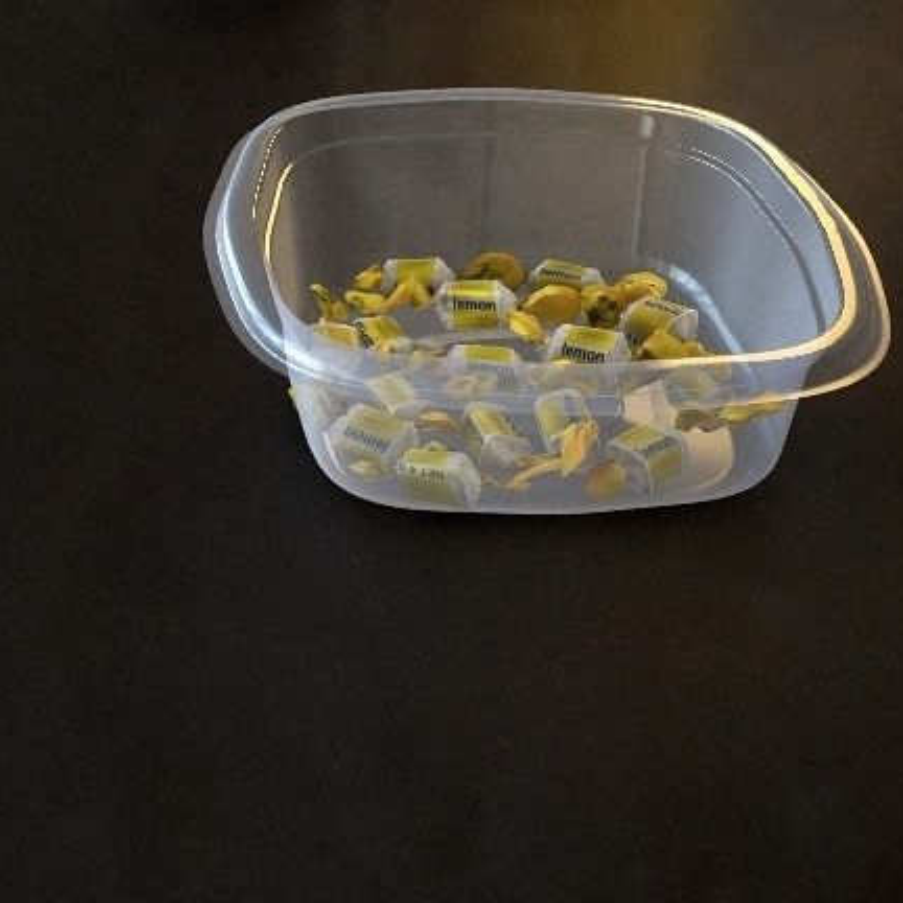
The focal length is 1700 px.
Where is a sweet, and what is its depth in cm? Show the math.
Pixel: (458, 310)
Edges: (389, 298), (578, 313)
Size in pixels = sqrt((578 - 389)^2 + (313 - 298)^2) = 190 px
Actual size: about 5.8 cm
Depth = focal length * actual size / size in pixels = 1700 * 5.8 / 190 = 51.9 cm
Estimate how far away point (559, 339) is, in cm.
49.2
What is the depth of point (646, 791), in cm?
36.6
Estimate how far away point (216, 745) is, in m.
0.38
